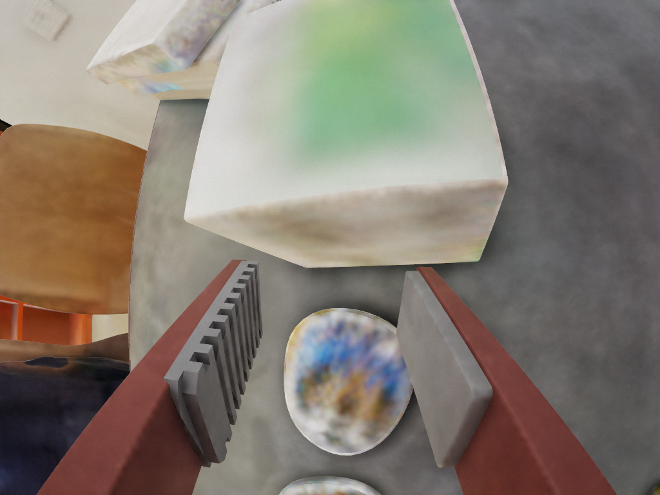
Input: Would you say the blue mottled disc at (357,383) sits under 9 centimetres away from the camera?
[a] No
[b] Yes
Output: [a] No
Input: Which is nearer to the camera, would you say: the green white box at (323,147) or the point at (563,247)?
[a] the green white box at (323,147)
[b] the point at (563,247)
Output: [a] the green white box at (323,147)
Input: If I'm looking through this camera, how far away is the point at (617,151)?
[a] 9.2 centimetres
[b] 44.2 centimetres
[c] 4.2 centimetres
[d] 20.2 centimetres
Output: [a] 9.2 centimetres
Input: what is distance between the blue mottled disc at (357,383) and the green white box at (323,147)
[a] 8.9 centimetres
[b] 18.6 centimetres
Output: [a] 8.9 centimetres
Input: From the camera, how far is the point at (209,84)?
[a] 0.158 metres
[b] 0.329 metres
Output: [a] 0.158 metres
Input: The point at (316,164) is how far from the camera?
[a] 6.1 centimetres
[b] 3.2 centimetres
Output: [a] 6.1 centimetres
